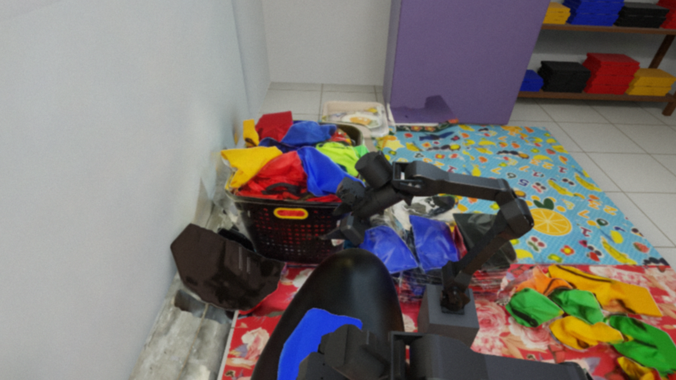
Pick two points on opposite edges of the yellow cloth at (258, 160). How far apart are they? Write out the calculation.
Physical size: about 17.5 cm
Edge pixels: (230, 168), (282, 155)
Size in pixels = sqrt((282 - 230)^2 + (168 - 155)^2) = 54 px
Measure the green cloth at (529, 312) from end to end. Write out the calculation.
Physical size: about 12.9 cm
Edge pixels: (521, 324), (544, 295)
Size in pixels = sqrt((544 - 521)^2 + (324 - 295)^2) = 37 px
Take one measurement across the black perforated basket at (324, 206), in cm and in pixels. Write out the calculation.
Physical size: about 38.8 cm
Edge pixels: (237, 210), (344, 242)
Size in pixels = sqrt((344 - 237)^2 + (242 - 210)^2) = 112 px
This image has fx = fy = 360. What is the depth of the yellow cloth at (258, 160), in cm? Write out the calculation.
Distance from the camera = focal length * physical size / size in pixels = 360 * 17.5 / 54 = 116.7 cm
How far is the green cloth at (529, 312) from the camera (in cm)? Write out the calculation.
Distance from the camera = focal length * physical size / size in pixels = 360 * 12.9 / 37 = 125.5 cm
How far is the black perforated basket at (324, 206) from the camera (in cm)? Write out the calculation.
Distance from the camera = focal length * physical size / size in pixels = 360 * 38.8 / 112 = 124.7 cm
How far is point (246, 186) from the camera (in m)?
1.13
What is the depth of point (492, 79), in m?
2.17
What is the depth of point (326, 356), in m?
0.45
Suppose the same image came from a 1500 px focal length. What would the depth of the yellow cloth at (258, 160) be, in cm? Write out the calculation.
Distance from the camera = focal length * physical size / size in pixels = 1500 * 17.5 / 54 = 486.1 cm
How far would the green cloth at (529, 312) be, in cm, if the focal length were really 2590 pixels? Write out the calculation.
Distance from the camera = focal length * physical size / size in pixels = 2590 * 12.9 / 37 = 903.0 cm
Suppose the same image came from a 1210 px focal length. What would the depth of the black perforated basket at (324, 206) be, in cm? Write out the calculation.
Distance from the camera = focal length * physical size / size in pixels = 1210 * 38.8 / 112 = 419.2 cm
